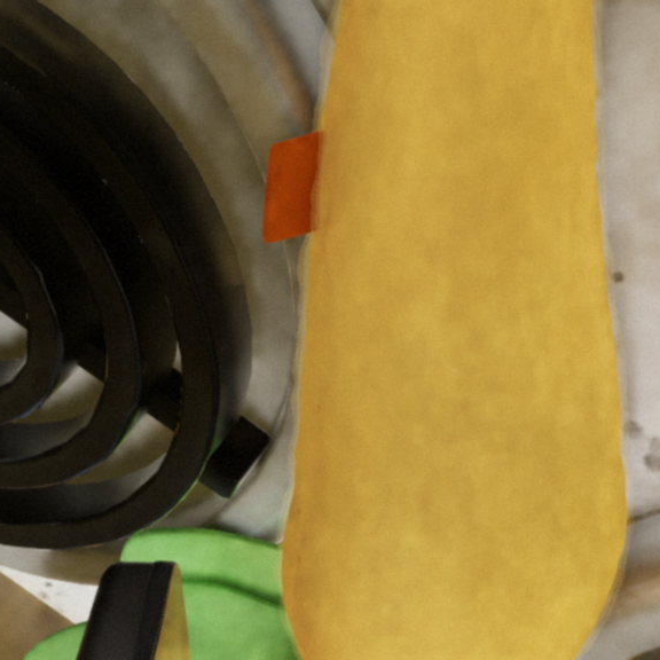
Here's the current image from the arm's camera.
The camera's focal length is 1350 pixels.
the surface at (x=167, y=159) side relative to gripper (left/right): left
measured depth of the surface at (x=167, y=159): 16 cm
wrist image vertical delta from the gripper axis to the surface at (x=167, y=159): 3 cm up
